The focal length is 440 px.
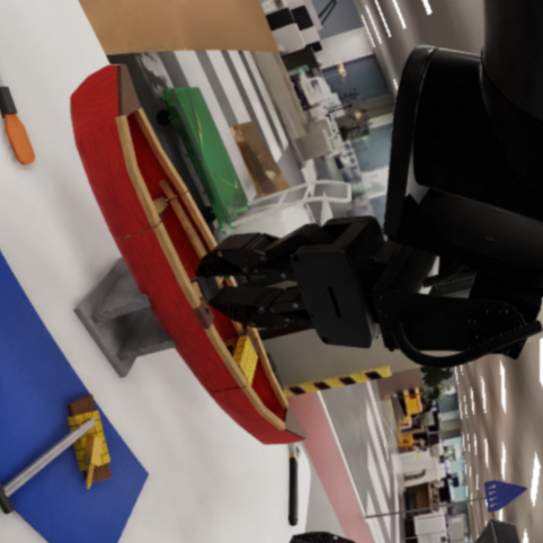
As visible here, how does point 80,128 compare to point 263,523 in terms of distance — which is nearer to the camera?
point 80,128

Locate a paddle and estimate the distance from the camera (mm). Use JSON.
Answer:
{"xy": [10, 119], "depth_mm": 339}

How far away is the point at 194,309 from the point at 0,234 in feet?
0.568

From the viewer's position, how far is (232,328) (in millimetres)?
466

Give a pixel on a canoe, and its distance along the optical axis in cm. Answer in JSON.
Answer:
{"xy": [248, 407], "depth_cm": 42.1}

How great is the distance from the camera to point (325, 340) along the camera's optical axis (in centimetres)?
32.5

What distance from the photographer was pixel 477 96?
17.3cm

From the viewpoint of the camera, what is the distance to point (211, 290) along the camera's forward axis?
395mm

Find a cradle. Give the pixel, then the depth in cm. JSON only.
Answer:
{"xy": [115, 294], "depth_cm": 40.1}

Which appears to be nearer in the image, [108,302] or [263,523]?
[108,302]

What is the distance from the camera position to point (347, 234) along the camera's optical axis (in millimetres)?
292

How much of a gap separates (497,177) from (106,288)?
0.354 metres

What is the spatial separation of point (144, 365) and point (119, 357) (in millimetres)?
57

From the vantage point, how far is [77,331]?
0.367 meters

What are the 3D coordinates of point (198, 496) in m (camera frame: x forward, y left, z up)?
(0.463, 0.084, -0.261)

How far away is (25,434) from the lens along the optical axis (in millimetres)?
271

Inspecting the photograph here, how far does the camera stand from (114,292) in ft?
1.340

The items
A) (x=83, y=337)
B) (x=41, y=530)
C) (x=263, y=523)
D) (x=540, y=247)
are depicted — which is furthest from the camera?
(x=263, y=523)

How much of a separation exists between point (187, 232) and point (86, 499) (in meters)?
0.254

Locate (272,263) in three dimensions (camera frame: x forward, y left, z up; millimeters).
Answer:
(344, 0, 7)
